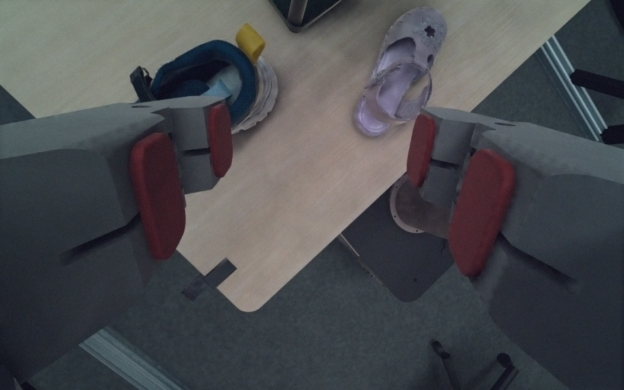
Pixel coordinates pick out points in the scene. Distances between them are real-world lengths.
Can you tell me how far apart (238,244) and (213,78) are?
19.9cm

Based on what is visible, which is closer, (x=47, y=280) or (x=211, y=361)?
(x=47, y=280)

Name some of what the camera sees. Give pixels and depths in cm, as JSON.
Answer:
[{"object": "purple sandal", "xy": [404, 49], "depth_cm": 35.4}]

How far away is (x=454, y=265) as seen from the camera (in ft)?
3.805

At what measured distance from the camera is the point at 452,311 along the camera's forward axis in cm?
117.7

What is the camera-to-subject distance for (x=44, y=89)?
29.2 centimetres

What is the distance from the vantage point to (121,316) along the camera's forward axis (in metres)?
0.911

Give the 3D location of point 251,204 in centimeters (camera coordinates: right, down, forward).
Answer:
(-7.9, 1.2, 34.7)

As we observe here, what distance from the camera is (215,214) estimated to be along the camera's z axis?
0.339 m

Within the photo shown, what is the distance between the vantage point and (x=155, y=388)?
89.5 cm

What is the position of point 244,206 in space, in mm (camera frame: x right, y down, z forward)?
(-88, 15, 345)

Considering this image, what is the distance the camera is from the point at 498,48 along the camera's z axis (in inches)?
15.73

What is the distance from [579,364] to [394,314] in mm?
1210

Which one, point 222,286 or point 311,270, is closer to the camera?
point 222,286

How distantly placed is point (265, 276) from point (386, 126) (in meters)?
0.258

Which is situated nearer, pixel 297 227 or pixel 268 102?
pixel 268 102

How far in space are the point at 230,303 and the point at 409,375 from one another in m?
0.837

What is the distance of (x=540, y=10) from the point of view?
1.340ft
